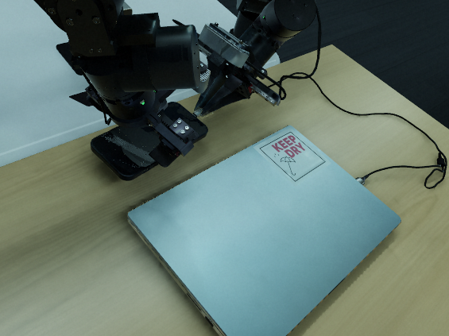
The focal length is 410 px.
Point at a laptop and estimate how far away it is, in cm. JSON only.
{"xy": [238, 227], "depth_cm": 52.0}
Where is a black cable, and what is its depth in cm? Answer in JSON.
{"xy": [442, 160], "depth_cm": 72.0}
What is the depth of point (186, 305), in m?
0.463
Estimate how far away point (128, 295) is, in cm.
45.7
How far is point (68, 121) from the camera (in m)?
0.611
